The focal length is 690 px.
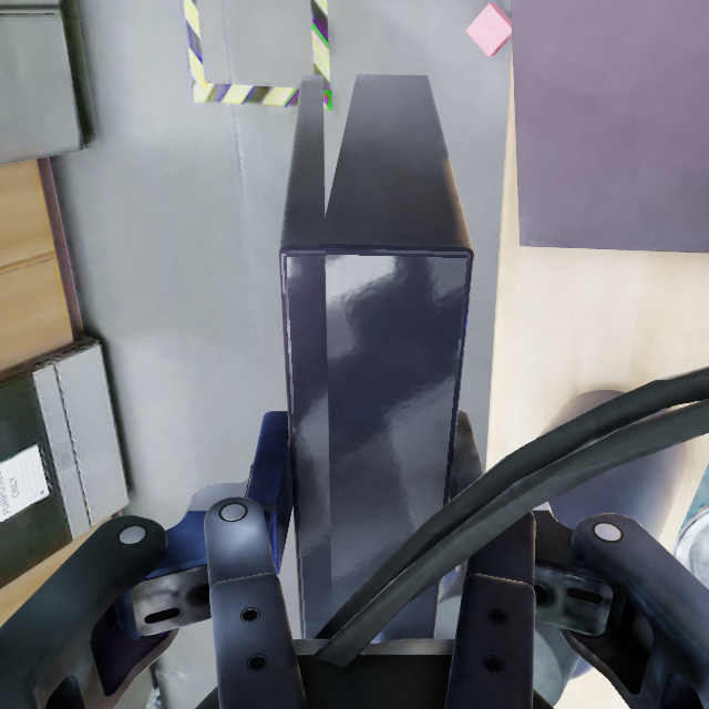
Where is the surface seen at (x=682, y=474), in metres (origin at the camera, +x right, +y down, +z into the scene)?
(0.206, 0.075, 0.433)

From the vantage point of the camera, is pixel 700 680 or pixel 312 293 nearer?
pixel 700 680

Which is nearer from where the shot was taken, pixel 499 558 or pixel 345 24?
pixel 499 558

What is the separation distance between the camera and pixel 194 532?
0.139 meters

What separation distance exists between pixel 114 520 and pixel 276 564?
3.7 cm

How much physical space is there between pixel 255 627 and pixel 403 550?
1.02 inches

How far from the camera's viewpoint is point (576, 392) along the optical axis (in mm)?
480

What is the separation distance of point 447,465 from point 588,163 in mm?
301

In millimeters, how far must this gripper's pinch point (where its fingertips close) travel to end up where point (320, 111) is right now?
109

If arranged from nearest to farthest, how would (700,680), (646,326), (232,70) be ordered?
(700,680)
(646,326)
(232,70)

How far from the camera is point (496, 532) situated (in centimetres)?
10.0

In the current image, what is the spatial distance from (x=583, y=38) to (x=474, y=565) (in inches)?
13.48

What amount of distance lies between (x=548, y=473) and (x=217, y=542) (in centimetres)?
6.4

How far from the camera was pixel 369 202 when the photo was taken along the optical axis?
14.9 cm

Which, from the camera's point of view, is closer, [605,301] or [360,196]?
[360,196]

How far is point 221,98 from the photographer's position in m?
1.884

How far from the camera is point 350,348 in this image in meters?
0.139

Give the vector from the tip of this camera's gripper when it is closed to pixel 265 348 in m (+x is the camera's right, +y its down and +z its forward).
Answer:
(-0.282, -0.042, 1.977)

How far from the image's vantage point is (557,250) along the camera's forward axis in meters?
0.449

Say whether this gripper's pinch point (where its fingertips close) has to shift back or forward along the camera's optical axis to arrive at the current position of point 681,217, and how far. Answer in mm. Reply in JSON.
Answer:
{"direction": "forward", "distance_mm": 197}

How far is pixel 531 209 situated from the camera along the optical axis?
1.403 ft

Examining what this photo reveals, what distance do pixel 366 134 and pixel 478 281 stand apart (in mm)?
1481

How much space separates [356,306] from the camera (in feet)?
0.440

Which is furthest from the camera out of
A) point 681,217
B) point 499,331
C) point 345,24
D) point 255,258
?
point 255,258

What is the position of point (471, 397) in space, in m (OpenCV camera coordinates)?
(0.302, 0.110, 1.779)

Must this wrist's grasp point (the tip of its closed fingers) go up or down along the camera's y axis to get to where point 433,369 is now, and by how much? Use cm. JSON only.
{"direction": "up", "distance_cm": 2.0}

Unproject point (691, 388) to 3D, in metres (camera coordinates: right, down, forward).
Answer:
(0.049, 0.005, 0.099)
